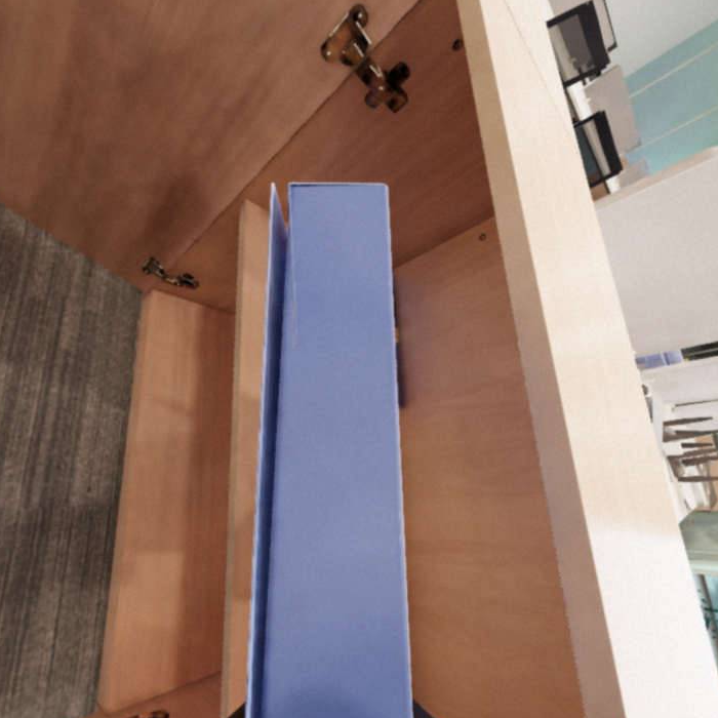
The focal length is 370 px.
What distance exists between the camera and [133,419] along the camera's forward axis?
2.605ft

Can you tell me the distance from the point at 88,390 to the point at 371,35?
0.816m

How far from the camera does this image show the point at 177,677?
688 mm

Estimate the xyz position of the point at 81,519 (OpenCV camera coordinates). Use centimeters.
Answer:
(-57.1, 33.3, 70.0)

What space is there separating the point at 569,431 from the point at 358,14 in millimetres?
467

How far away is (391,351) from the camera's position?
0.114 meters

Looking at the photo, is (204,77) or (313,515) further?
(204,77)

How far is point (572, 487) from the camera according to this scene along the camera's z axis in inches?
8.22

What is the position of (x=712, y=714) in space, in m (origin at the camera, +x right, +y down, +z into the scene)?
(0.316, 0.324, 0.340)

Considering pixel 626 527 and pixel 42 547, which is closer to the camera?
pixel 626 527

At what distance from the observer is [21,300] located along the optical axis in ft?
2.405

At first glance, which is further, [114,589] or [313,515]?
[114,589]

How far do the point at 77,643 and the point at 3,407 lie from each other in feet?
1.557

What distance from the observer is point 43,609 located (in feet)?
2.030

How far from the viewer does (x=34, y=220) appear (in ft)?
2.419

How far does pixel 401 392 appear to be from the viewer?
772mm

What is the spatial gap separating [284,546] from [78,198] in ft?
2.764
